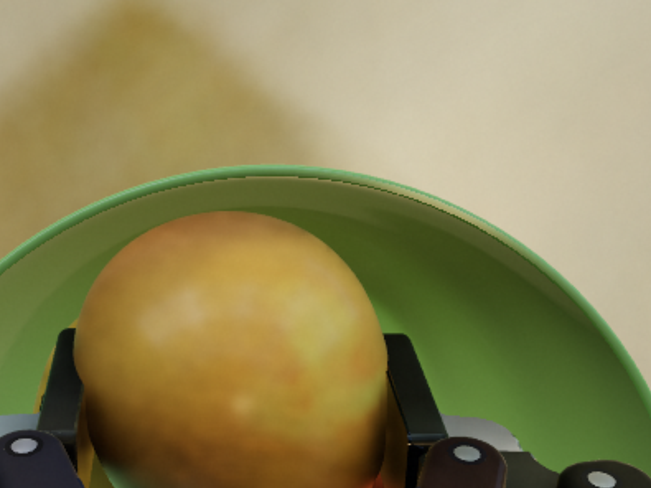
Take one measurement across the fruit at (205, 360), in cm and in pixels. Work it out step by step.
Physical size ~ 5.4 cm
Endpoints: (74, 360), (387, 360)
Size in pixels = 387 - 74 = 313 px
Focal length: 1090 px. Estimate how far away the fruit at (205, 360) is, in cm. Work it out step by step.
Depth = focal length * physical size / size in pixels = 1090 * 5.4 / 313 = 18.8 cm
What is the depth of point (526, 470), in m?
0.169
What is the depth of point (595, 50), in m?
0.271
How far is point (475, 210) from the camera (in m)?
0.275
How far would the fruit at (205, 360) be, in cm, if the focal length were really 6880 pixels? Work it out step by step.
Depth = focal length * physical size / size in pixels = 6880 * 5.4 / 313 = 118.7 cm
